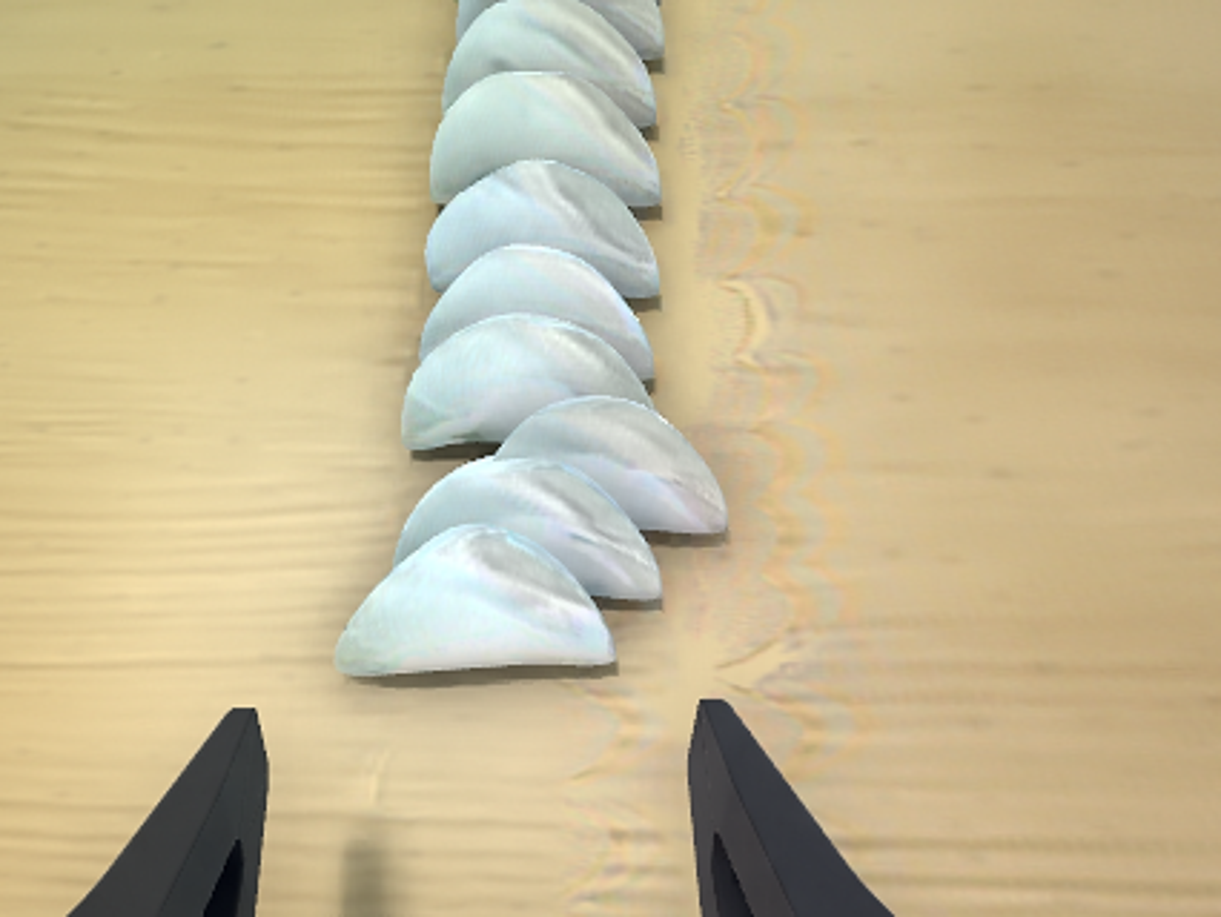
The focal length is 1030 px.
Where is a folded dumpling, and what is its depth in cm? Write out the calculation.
Position in the image: (505, 586)
Endpoints: (469, 524), (476, 667)
Apparent span = sqrt((476 - 469)^2 + (667 - 524)^2) = 143 px
Real span ≈ 2.4 cm
Depth = focal length * real span / apparent span = 1030 * 2.4 / 143 = 17.3 cm
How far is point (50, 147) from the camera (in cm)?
22.2
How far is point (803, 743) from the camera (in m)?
0.170
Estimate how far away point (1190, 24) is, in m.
0.219
